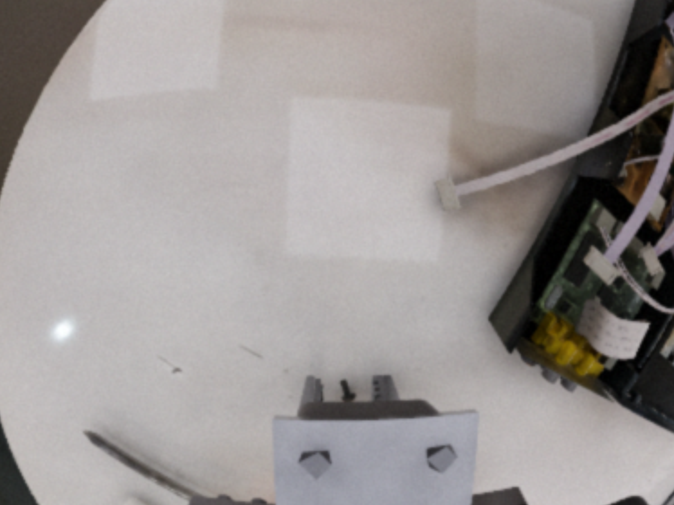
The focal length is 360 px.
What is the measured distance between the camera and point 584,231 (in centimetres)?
12.1

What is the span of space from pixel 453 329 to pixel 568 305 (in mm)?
50

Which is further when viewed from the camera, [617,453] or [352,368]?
[617,453]

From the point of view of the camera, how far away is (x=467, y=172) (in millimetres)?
126

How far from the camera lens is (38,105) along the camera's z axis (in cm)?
11.4

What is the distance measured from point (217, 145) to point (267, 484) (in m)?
0.17

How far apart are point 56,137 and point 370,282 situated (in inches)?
5.77

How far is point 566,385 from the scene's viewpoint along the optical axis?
0.413ft

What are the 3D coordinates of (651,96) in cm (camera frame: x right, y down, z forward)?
(13.5, -6.8, 10.5)

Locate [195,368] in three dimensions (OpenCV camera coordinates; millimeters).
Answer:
(-61, 50, 144)

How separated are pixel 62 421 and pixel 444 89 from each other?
258 millimetres

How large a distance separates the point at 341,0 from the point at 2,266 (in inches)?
7.90

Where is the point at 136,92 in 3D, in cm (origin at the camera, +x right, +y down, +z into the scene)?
(-7.7, -6.2, 11.6)

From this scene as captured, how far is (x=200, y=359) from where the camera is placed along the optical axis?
0.470ft

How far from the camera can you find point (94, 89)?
0.12m

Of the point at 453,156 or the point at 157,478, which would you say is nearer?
the point at 453,156

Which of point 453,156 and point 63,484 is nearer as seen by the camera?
point 453,156

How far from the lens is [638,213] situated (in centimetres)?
8.8

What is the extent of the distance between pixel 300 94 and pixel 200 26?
0.158ft

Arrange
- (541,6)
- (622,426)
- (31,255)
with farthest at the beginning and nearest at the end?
(622,426), (31,255), (541,6)

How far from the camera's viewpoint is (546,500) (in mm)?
175

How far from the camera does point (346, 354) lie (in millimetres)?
143

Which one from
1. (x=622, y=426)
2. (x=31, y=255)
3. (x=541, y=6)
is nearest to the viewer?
(x=541, y=6)
